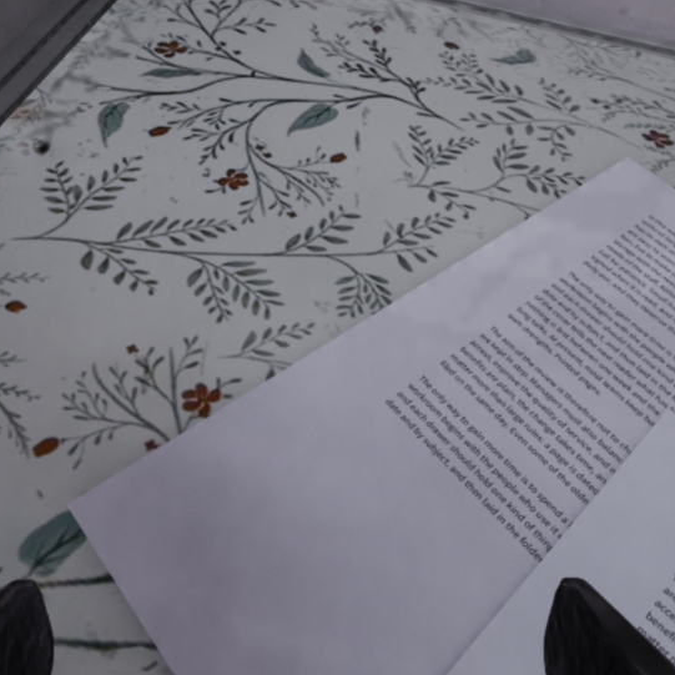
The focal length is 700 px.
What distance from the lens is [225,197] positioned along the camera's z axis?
0.990ft

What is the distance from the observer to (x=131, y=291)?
0.876ft

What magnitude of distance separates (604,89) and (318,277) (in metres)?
0.217

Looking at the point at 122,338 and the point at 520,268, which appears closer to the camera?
the point at 122,338

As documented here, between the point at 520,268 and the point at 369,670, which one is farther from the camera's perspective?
the point at 520,268

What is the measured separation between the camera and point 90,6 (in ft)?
1.319

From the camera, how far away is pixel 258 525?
21.5cm

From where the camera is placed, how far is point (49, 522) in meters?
0.212

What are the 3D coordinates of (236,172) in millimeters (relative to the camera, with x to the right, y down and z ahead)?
(-45, -74, 312)

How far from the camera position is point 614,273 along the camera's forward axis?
29.4 centimetres

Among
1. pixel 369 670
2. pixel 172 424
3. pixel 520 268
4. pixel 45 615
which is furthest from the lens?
pixel 520 268

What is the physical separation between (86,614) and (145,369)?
83 millimetres

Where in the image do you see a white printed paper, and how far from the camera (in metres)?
(438, 477), 0.230 metres

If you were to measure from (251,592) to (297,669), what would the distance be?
0.025 meters

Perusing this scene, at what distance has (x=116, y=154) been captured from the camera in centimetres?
31.2

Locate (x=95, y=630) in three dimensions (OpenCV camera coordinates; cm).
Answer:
(-6.7, 8.2, 19.6)

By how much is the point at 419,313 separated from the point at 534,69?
0.198 meters

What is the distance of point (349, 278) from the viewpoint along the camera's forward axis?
0.922 feet
